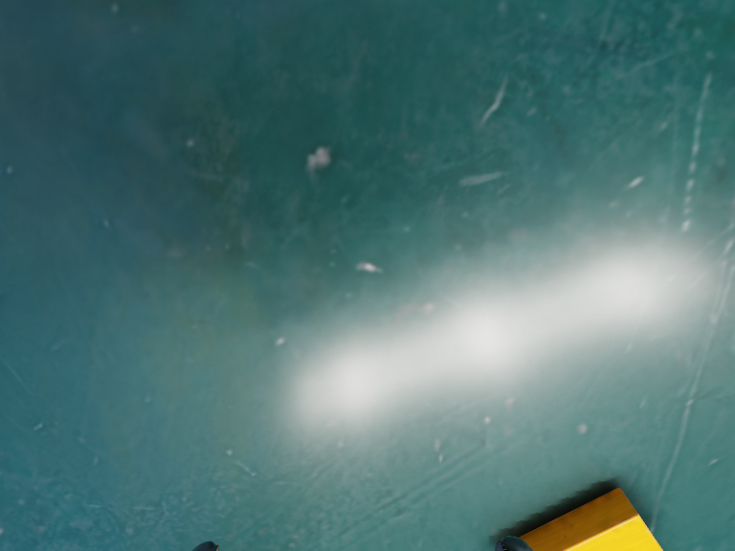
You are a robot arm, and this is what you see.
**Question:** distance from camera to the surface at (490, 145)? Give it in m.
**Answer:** ~0.140 metres

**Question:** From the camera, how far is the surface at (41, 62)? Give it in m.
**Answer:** ~0.136 metres

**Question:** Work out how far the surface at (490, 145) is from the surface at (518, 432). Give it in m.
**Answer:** ~0.108 metres

